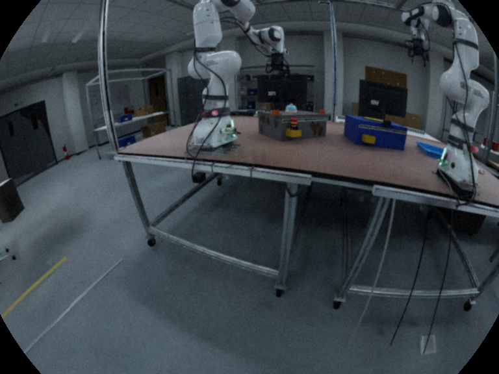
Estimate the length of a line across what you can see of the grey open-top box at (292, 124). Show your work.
Real size ≈ 12.1 cm
Edge pixels: (292, 114), (292, 140)
Size in the image = 140 − 114 = 26 px
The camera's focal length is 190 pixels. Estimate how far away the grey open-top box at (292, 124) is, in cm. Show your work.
Depth = focal length × real size / size in the image = 190 × 12.1 / 26 = 88.4 cm
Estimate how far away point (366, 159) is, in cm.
64.8
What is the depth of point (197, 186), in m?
1.75
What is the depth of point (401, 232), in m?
1.25
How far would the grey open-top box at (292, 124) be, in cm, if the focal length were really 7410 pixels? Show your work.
Depth = focal length × real size / size in the image = 7410 × 12.1 / 26 = 3448.5 cm
